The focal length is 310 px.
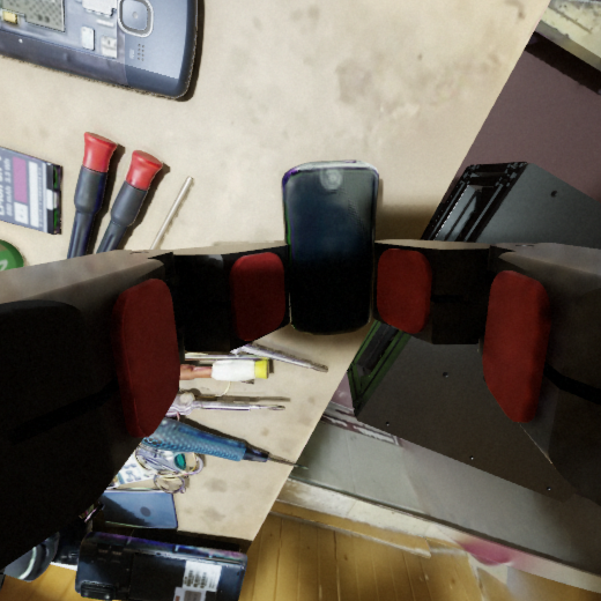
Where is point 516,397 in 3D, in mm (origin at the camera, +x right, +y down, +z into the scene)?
(50, 22, 70)

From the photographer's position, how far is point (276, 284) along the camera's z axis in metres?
0.13

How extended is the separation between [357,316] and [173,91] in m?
0.15

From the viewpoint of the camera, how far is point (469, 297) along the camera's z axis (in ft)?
0.38

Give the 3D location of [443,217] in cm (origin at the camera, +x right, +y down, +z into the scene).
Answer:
(28.8, -16.7, 60.1)

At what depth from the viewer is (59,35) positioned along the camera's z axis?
0.15 meters

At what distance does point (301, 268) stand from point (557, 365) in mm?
109

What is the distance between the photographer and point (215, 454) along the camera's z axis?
0.797 feet

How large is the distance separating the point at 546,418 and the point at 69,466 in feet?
0.30

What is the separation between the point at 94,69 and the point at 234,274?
0.451 ft

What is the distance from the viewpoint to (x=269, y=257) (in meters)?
0.13

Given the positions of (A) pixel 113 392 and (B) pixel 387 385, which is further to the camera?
(B) pixel 387 385

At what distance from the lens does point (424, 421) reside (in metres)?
0.60

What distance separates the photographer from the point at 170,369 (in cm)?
8.5

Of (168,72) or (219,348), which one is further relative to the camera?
(168,72)

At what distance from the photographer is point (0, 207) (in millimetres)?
187

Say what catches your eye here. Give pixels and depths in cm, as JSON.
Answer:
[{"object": "blue handled screwdriver", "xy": [179, 431], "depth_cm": 23.6}, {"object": "opened black smartphone", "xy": [114, 553], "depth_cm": 28.0}, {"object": "red capped screwdriver", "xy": [133, 185], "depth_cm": 17.1}, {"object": "opened black phone", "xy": [146, 579], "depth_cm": 28.9}]

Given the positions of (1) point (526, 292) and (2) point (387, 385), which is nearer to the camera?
(1) point (526, 292)
